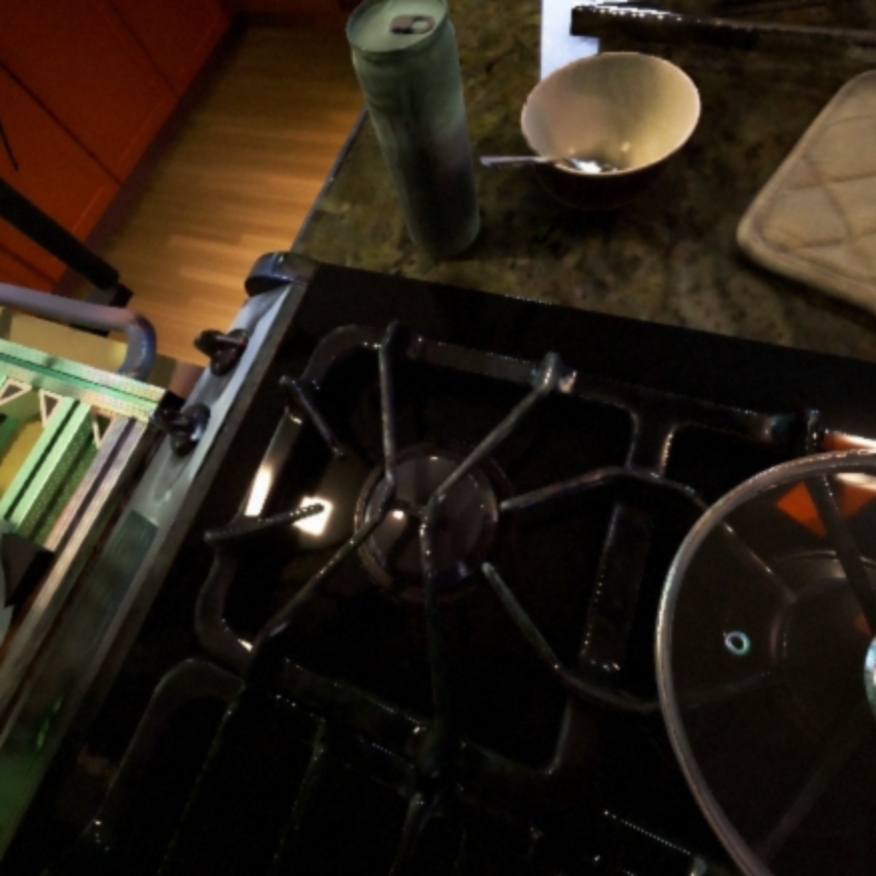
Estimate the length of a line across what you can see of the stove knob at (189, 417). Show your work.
Real size ≈ 3.7 cm
Opposite edges: (168, 433), (208, 405)
Size in the image = √((208 − 168)² + (433 − 405)²) = 49 px
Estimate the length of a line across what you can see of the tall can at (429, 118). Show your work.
Real size ≈ 5.4 cm
Opposite edges: (375, 130), (464, 111)
Size in the image = √((464 − 375)² + (130 − 111)²) = 91 px
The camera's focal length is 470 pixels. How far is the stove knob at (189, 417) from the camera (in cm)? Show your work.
Depth = focal length × real size / size in the image = 470 × 3.7 / 49 = 35.5 cm
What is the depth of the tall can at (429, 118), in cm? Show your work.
Depth = focal length × real size / size in the image = 470 × 5.4 / 91 = 27.9 cm
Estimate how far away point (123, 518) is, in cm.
40.7
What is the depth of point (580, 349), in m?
0.324
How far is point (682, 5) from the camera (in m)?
0.400
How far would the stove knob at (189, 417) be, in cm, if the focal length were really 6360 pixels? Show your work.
Depth = focal length × real size / size in the image = 6360 × 3.7 / 49 = 480.2 cm
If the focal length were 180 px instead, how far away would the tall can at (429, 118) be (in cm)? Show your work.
Depth = focal length × real size / size in the image = 180 × 5.4 / 91 = 10.7 cm
